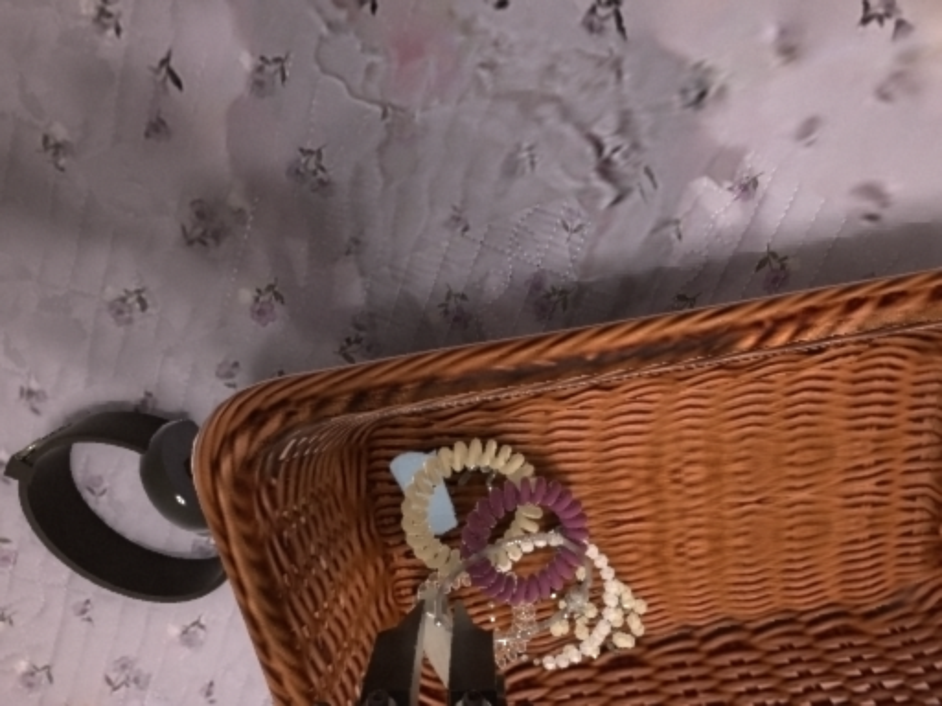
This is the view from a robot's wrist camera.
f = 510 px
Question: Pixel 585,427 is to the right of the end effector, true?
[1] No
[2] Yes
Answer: [2]

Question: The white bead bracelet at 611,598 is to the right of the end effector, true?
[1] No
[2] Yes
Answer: [2]

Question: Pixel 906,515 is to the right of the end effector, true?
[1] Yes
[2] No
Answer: [1]

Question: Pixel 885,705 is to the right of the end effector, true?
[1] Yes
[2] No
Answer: [1]

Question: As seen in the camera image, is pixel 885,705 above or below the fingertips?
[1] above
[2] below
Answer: [2]

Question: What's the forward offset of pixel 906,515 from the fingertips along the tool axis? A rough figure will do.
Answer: 1 in

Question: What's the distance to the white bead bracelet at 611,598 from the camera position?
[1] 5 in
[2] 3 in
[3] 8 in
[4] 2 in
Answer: [3]

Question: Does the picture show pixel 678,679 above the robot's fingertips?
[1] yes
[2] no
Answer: [2]

